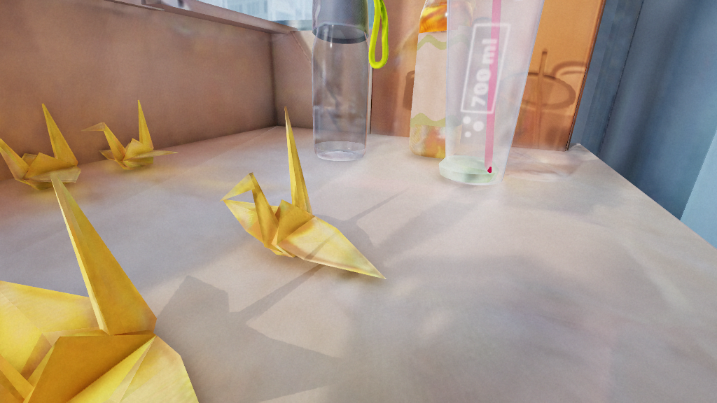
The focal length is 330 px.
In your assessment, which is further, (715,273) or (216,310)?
(715,273)

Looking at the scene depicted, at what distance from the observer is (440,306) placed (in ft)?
0.476

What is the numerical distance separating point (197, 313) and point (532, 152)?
474 mm

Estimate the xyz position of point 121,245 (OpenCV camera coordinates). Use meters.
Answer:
(-0.135, 0.025, 0.188)

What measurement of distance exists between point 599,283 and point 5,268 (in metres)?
0.295

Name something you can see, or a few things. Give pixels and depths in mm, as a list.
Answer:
- clear water bottle [347,100]: 361 mm
- finished crane [294,228]: 179 mm
- clear plastic cup [475,117]: 287 mm

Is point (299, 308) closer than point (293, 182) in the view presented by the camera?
Yes

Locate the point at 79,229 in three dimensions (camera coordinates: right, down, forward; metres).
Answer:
(-0.077, 0.008, 0.091)

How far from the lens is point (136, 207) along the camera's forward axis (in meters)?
0.240

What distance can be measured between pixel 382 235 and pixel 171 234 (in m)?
0.130

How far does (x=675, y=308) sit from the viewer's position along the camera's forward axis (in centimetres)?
14.9

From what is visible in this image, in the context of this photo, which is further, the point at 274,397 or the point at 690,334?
the point at 690,334

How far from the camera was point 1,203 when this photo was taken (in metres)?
0.240

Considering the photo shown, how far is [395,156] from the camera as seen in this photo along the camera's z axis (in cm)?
42.1

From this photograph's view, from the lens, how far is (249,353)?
0.386 ft

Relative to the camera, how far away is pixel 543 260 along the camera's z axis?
18.5cm

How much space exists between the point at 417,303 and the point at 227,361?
79 millimetres

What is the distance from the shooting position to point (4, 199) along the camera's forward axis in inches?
9.71
